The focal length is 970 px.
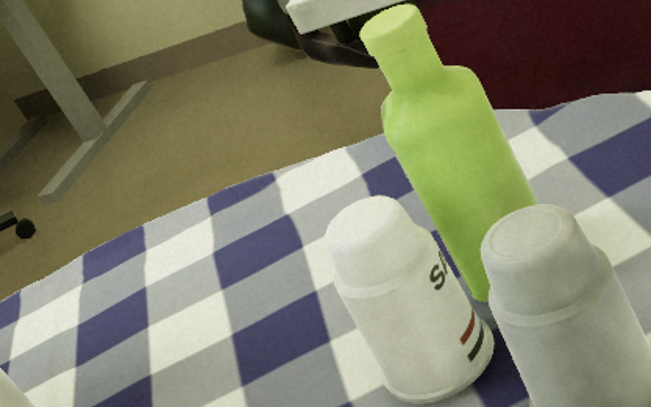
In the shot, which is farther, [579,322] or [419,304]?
[419,304]

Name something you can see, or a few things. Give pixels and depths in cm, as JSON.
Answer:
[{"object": "grey shaker", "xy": [526, 258], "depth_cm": 27.7}, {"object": "green bottle", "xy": [436, 158], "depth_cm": 34.4}, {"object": "white shaker", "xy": [414, 357], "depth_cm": 34.2}]

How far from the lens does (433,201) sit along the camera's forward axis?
1.167 ft

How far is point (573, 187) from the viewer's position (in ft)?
1.369

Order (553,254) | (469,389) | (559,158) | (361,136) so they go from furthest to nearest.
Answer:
(361,136) → (559,158) → (469,389) → (553,254)

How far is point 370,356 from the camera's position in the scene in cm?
38.9

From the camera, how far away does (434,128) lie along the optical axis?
13.30 inches

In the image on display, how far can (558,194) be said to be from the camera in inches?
16.49

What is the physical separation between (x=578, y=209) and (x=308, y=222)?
149 mm

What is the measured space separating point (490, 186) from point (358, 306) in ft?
0.216

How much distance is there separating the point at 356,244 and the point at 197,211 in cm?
26.1

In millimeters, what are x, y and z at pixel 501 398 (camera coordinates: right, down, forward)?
(61, 68, 337)

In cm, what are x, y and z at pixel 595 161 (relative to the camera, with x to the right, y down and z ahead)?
(11.8, -1.8, 42.6)

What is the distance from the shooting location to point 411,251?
330 mm

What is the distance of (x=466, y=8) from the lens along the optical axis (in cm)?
77.5

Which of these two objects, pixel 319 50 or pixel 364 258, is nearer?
pixel 364 258

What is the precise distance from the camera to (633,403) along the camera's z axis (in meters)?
0.297

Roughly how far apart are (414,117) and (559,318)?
9.4 cm
